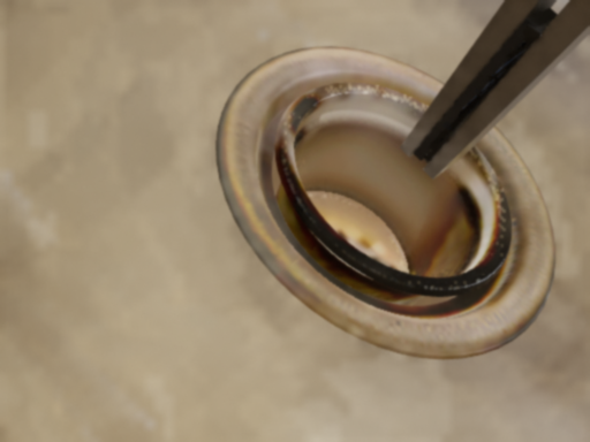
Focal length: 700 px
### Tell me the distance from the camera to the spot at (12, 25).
It's about 18.4 centimetres away.

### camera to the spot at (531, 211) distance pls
Approximately 22.3 centimetres.

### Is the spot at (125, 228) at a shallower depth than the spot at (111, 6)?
yep

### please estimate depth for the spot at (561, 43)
I'd estimate 15.8 centimetres.

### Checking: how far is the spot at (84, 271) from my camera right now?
That's 15.3 centimetres.

